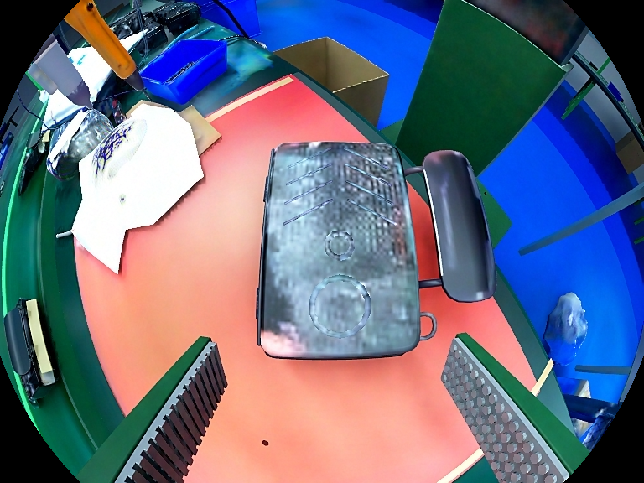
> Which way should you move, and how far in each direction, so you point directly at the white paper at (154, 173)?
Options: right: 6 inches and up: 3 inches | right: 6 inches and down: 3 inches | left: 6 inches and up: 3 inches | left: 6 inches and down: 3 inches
left: 6 inches and up: 3 inches
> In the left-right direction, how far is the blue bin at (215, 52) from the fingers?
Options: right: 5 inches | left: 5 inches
left: 5 inches
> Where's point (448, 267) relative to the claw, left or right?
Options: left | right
right
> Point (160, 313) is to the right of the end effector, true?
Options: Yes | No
No
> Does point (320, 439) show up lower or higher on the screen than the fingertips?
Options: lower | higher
lower
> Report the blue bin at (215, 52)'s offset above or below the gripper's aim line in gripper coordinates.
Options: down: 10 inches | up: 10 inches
up: 10 inches
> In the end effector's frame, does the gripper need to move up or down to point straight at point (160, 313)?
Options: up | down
down
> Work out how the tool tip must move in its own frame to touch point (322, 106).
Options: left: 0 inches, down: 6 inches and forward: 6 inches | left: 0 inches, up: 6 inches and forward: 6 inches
left: 0 inches, up: 6 inches and forward: 6 inches
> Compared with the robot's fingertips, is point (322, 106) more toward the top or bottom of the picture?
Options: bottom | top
top
